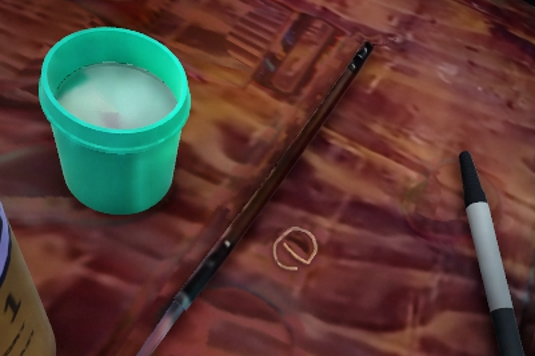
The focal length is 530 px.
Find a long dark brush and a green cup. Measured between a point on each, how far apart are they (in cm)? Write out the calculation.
Long dark brush: at (291, 156), depth: about 31.9 cm
Green cup: at (123, 143), depth: about 22.3 cm
Difference across the image: about 6.8 cm
Depth difference = 31.9 - 22.3 = 9.6 cm
Distance = sqrt(difference across the image^2 + depth difference^2) = sqrt(6.8^2 + 9.6^2) = 11.8 cm
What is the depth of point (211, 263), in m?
0.275
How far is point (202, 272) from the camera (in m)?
0.271
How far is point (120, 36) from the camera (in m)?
0.245
